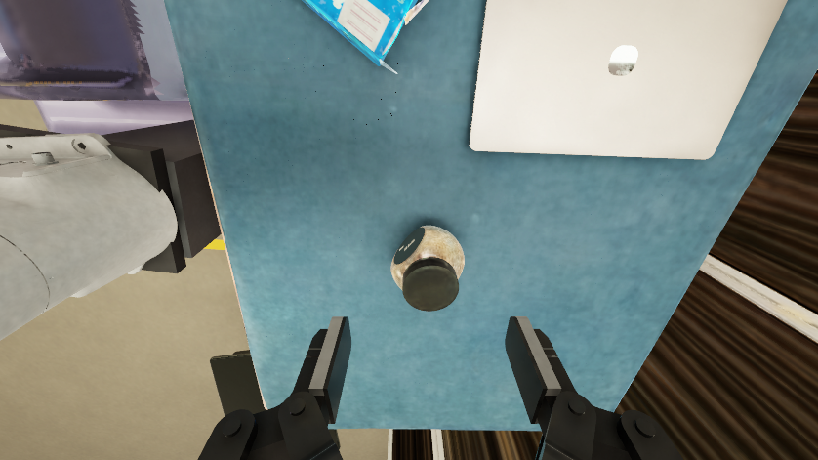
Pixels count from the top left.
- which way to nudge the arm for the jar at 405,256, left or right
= left
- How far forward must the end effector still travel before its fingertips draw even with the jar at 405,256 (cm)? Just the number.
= 20.1
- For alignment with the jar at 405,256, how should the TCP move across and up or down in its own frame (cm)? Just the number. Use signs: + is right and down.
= [-1.5, 9.3]
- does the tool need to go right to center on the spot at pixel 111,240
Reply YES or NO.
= NO.
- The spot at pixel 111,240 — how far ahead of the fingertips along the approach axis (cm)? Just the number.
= 16.3
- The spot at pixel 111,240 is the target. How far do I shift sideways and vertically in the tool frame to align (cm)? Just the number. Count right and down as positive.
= [-32.3, 4.8]
